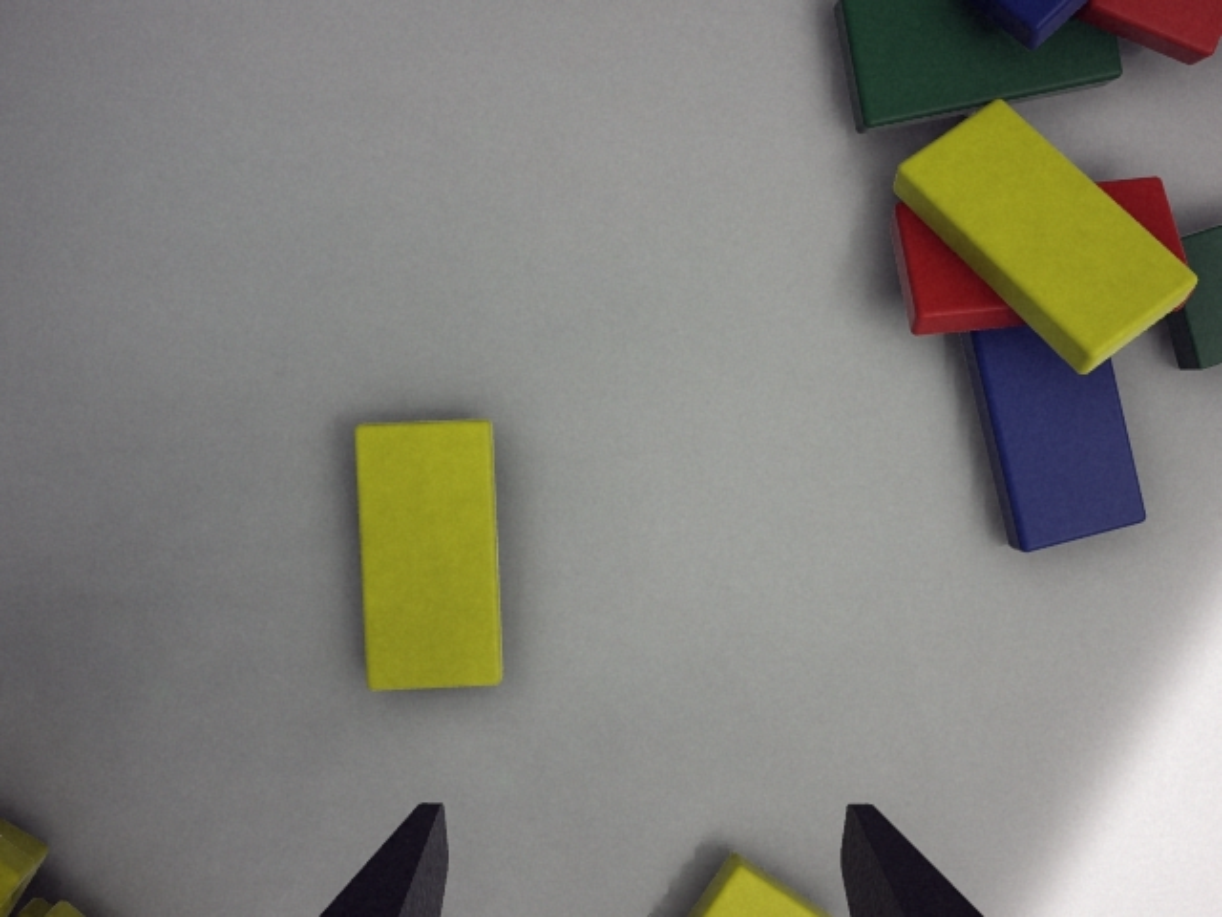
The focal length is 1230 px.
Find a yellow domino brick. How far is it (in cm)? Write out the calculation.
Location: (421, 644)
Endpoints: (423, 420), (434, 687)
Apparent span = √((434 − 423)² + (687 − 420)²) = 267 px
Actual span ≈ 4.2 cm
Depth = focal length × actual span / apparent span = 1230 × 4.2 / 267 = 19.3 cm
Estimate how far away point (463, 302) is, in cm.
19.9
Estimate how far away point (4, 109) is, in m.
0.193
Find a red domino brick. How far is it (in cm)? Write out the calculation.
Location: (953, 289)
Endpoints: (907, 318), (963, 262)
Apparent span = √((963 − 907)² + (318 − 262)²) = 79 px
Actual span ≈ 1.2 cm
Depth = focal length × actual span / apparent span = 1230 × 1.2 / 79 = 18.7 cm
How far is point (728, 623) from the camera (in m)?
0.204
